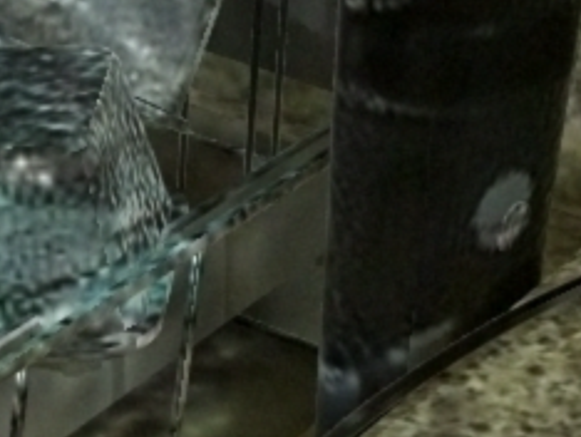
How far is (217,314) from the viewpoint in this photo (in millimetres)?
870

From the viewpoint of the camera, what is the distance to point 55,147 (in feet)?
2.456

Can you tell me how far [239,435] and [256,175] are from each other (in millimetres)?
95

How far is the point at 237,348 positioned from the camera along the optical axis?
3.054 feet

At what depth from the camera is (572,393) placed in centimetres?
70.8

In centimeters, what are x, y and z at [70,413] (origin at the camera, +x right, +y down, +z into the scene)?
(-7.2, 6.4, 80.3)

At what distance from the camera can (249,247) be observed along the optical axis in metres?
0.875

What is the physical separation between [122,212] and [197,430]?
0.132 m

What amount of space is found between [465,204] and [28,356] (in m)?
0.159

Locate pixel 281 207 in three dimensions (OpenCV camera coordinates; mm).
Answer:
(-3, -4, 887)

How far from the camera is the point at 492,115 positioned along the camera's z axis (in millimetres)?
756

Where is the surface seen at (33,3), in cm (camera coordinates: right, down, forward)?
(-9.7, -8.1, 91.8)

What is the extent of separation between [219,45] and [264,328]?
18.8cm

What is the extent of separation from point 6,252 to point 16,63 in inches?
2.97

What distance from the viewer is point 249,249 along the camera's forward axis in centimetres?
87.6

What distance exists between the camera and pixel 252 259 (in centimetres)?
88.0

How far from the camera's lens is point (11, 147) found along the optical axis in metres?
0.750
